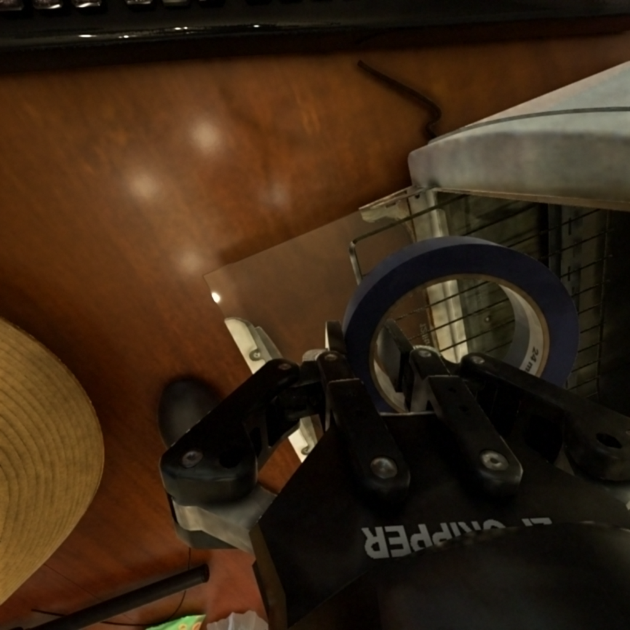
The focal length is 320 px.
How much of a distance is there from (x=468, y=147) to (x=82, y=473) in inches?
13.64

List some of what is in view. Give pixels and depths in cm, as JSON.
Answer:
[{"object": "thin dark cable", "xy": [368, 69], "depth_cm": 22.3}, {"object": "long black bar", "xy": [70, 620], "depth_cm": 37.7}]

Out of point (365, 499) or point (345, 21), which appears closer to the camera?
point (365, 499)

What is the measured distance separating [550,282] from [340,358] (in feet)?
0.318

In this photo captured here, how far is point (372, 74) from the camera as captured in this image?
0.743 feet

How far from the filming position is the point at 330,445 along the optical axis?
8.8 cm

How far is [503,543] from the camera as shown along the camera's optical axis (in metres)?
0.039

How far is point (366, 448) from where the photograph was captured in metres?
0.077

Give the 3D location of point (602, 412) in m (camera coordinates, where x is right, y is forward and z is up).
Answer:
(0.084, 0.094, -0.029)

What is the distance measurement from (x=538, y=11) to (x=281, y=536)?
323 millimetres

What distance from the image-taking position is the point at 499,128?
14.8 cm

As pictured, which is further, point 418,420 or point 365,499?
point 418,420

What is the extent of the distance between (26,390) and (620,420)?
310 millimetres

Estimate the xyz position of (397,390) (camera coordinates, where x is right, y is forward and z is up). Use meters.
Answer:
(0.037, 0.143, -0.034)

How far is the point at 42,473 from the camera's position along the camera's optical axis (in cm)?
22.5

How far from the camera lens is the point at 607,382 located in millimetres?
347

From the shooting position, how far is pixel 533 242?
27.8cm

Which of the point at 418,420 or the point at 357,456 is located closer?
the point at 357,456
